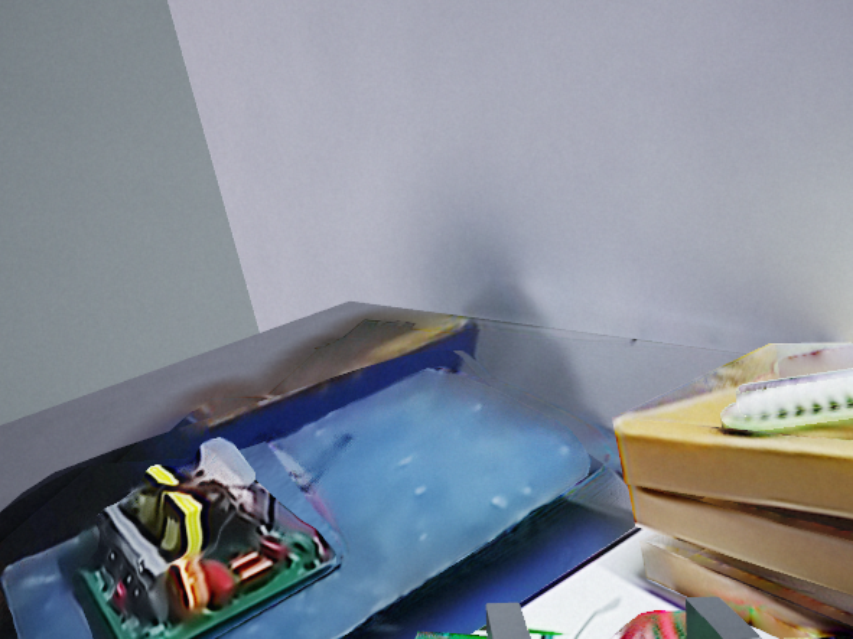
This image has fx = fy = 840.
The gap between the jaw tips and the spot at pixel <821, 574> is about 0.291 m.
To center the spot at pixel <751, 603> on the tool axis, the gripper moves 0.138 m right and 0.094 m down.
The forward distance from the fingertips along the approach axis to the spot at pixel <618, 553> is 0.354 m.
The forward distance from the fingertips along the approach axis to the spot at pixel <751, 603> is 0.250 m.
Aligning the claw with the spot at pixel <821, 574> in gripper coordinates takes 0.164 m right and 0.071 m down.
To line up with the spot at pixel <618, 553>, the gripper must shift right.
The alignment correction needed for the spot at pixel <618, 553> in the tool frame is 0.098 m right and 0.104 m down.
